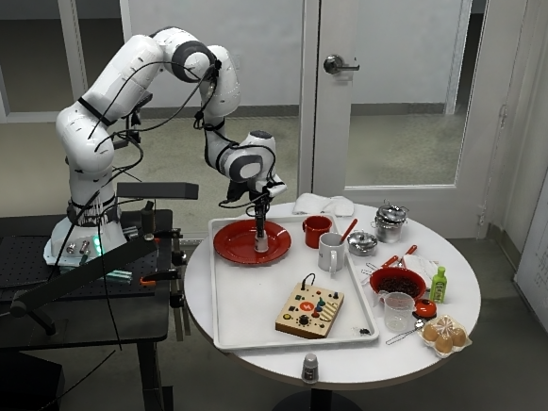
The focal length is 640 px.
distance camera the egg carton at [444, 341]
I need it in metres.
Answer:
Depth: 1.66 m.
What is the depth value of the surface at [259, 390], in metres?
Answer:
Depth: 2.56 m.
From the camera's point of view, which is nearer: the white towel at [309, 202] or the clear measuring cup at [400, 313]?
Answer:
Pretty sure it's the clear measuring cup.
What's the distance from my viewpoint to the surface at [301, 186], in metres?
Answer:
3.24 m.
